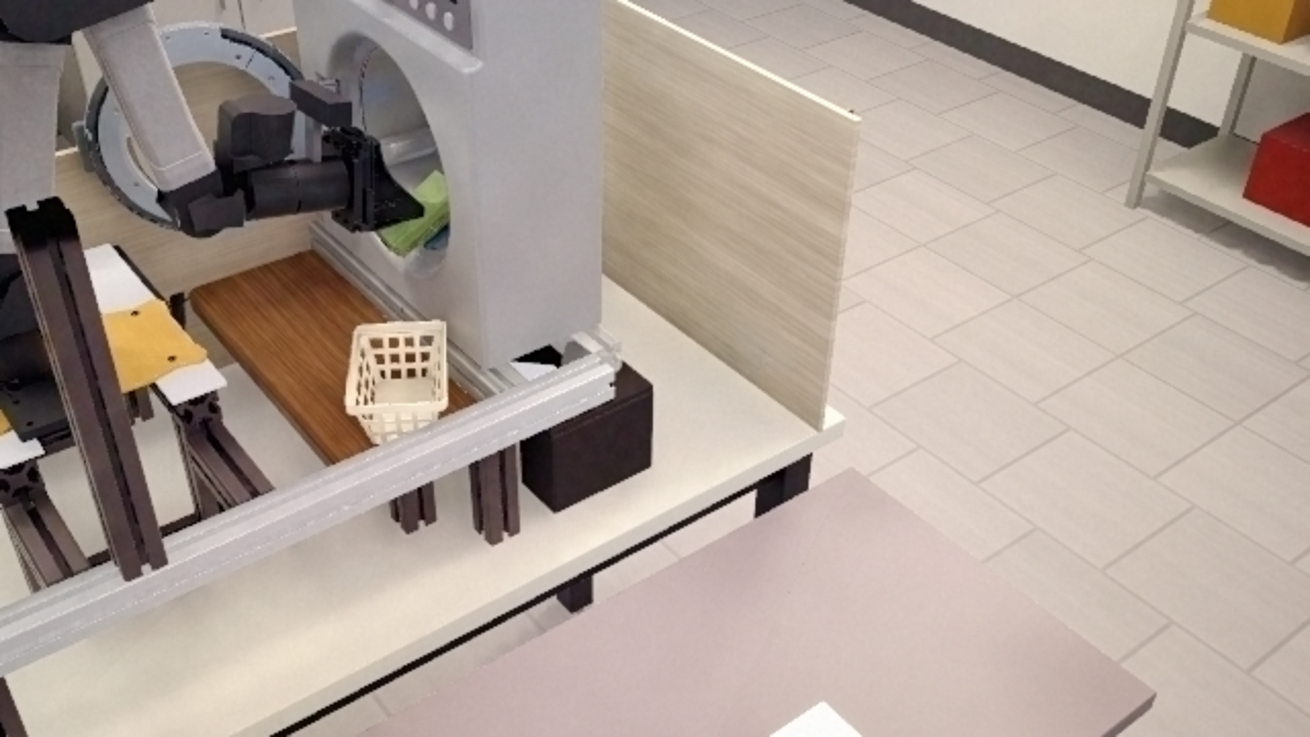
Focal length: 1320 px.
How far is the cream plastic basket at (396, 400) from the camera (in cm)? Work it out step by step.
Actual span: about 10.2 cm
Edge pixels: (345, 382), (445, 382)
Span in pixels = 445 - 345 = 100 px
Depth = focal length * actual span / span in pixels = 1320 * 10.2 / 100 = 134.6 cm
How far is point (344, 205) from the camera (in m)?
1.383
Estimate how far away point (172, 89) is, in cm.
120.7
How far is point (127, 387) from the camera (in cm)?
128.0
